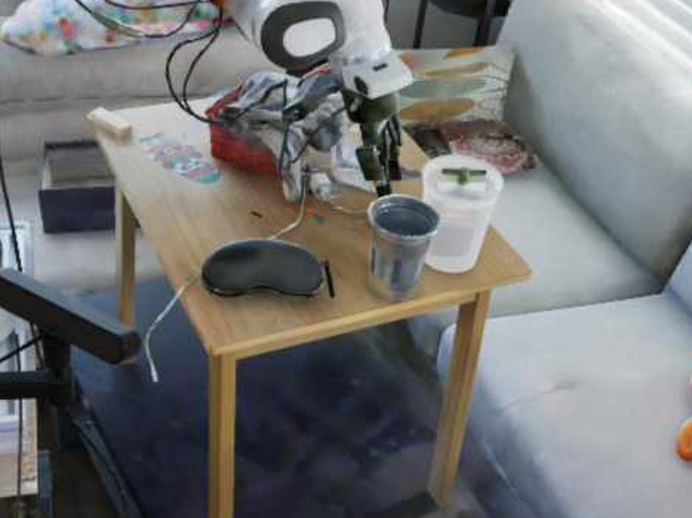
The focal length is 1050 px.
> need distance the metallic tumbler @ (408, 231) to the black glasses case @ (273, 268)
Approximately 20 cm.
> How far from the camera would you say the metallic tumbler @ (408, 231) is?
Approximately 146 cm.
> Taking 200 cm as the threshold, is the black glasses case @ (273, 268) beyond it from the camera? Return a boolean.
False
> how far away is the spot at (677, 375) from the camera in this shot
Approximately 218 cm.
